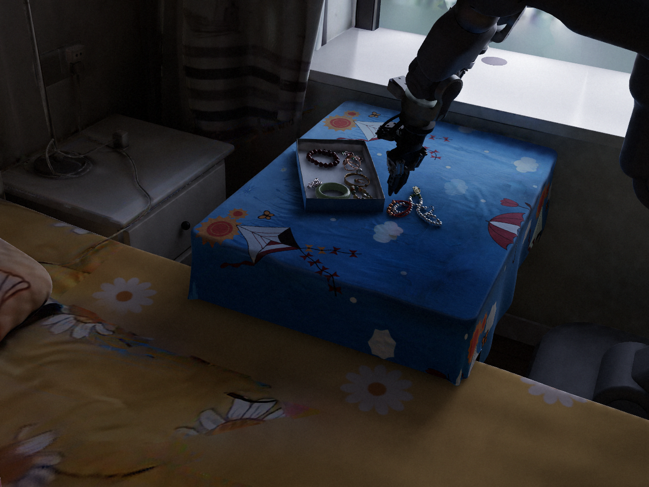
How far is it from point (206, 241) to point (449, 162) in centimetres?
70.0

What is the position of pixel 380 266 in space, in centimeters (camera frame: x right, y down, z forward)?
(11.2, 4.5, 158.8)

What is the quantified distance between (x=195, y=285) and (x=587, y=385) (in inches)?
37.40

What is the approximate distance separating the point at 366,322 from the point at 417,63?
0.508 metres

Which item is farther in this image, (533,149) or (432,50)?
(533,149)

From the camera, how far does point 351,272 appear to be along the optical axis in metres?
1.564

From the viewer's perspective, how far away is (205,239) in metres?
1.632

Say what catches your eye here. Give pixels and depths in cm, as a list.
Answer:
- white pearl necklace [416, 190]: 184.9 cm
- green jade bangle [338, 186]: 182.6 cm
- dark red bead bracelet [329, 153]: 197.2 cm

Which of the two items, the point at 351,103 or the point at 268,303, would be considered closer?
the point at 268,303

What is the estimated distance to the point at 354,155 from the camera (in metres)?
1.935

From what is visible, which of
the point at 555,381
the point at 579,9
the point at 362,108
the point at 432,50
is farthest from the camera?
the point at 362,108

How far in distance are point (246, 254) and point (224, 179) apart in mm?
801

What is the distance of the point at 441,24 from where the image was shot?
1.309 meters

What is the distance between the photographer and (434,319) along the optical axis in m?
1.482

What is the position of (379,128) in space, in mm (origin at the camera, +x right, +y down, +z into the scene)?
(115, -241, 1667)

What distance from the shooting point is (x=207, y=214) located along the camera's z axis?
2.325m

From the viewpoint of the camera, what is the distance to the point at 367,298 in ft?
5.003

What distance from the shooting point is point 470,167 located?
1.986m
